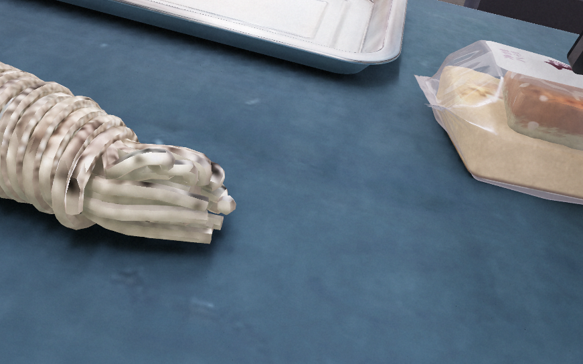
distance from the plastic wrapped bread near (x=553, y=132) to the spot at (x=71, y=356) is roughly 8.5 inches
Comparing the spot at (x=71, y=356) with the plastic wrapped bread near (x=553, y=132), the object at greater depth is the plastic wrapped bread near (x=553, y=132).
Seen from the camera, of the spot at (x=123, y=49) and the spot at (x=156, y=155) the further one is the spot at (x=123, y=49).
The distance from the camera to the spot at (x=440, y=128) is 13.7 inches.
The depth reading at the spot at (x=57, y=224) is 9.1 inches.
